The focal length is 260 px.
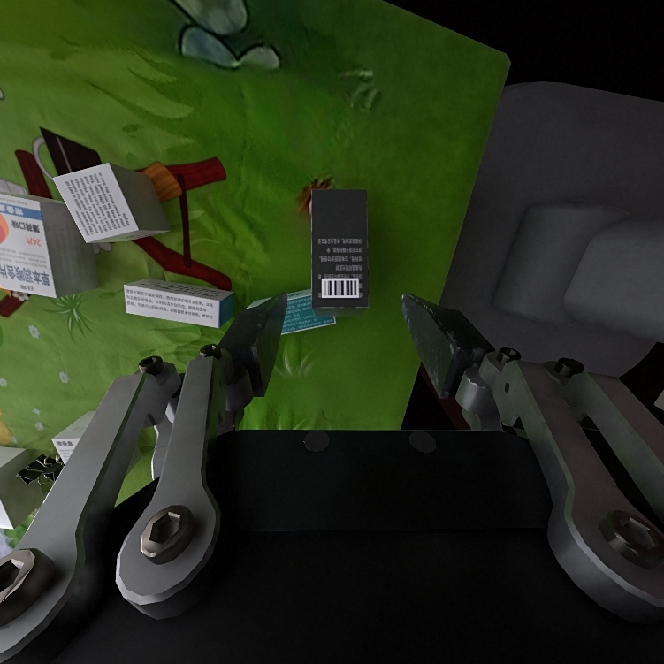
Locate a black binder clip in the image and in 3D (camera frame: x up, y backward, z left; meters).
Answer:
(25, 475), at (-0.152, -0.272, 0.325)

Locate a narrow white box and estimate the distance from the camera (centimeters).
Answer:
(190, 310), 20.2 centimeters

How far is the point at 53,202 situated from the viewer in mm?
179

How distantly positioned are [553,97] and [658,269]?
1.023ft

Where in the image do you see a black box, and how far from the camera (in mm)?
[344, 274], 167 mm

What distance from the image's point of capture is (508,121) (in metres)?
0.43

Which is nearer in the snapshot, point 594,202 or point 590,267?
point 590,267

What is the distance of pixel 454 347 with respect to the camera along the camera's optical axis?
0.258ft

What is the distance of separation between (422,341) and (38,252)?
26.0 centimetres

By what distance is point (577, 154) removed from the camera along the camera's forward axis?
0.44 m

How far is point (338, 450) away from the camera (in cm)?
4.5

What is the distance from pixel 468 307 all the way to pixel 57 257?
1.942 ft

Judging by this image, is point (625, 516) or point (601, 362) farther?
point (601, 362)

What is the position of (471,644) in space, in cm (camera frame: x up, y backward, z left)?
(-3.2, -2.7, -1.4)

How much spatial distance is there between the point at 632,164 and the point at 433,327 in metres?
0.66

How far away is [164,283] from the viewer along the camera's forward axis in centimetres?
21.5

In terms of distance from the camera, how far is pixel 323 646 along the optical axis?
0.087 feet

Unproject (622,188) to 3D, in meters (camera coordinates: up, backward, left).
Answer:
(0.250, -0.462, -0.511)

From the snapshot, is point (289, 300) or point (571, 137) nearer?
point (289, 300)

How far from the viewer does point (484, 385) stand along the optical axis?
7.1cm
